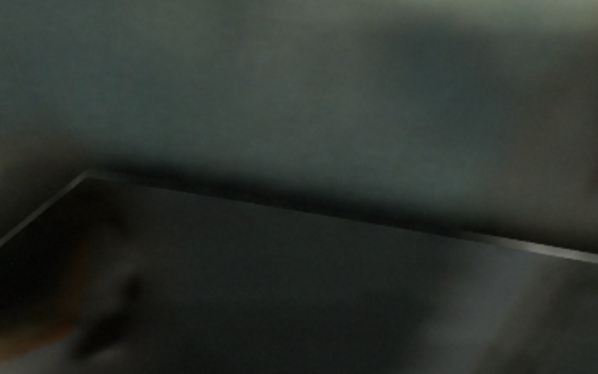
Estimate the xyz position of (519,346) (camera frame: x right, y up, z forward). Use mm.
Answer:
(17, -12, 79)

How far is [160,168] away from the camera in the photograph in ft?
0.224

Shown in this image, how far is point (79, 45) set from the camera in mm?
61

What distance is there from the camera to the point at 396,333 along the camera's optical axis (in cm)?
7.7

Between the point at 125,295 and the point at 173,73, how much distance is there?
1.9cm

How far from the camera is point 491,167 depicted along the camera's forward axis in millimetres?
69

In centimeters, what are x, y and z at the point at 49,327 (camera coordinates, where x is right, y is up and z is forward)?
(-1.9, -1.1, 7.5)

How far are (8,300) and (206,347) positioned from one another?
0.63 inches

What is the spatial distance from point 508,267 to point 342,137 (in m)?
0.016

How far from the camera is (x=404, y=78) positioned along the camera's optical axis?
6.4 cm

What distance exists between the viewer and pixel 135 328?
0.249ft

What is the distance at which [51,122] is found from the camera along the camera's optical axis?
0.213 feet

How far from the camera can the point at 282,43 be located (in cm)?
6.1

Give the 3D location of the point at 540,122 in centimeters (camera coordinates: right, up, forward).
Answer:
(1.5, 0.4, 6.6)

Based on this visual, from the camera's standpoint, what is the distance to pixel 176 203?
0.067 m
